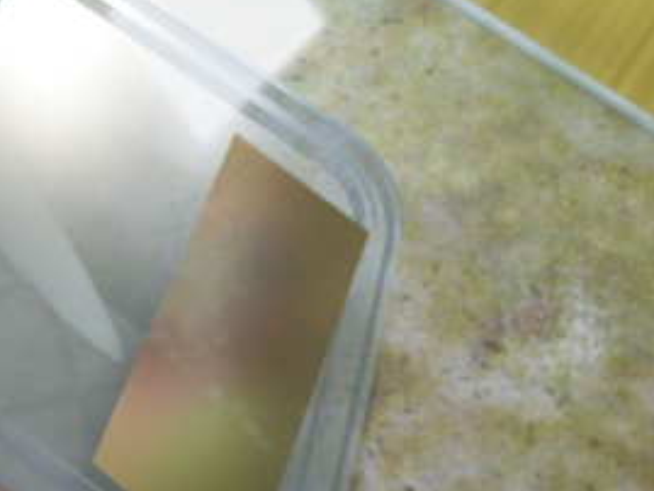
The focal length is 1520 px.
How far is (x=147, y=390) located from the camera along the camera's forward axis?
1.106 feet

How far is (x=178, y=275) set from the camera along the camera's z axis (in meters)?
0.350

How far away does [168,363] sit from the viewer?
1.118ft

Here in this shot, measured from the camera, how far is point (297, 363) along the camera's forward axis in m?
0.347

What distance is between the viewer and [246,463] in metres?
0.335

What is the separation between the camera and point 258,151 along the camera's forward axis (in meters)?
0.367

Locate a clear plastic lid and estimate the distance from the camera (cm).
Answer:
(176, 302), 34.7 cm

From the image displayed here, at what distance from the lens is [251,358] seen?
0.345 metres
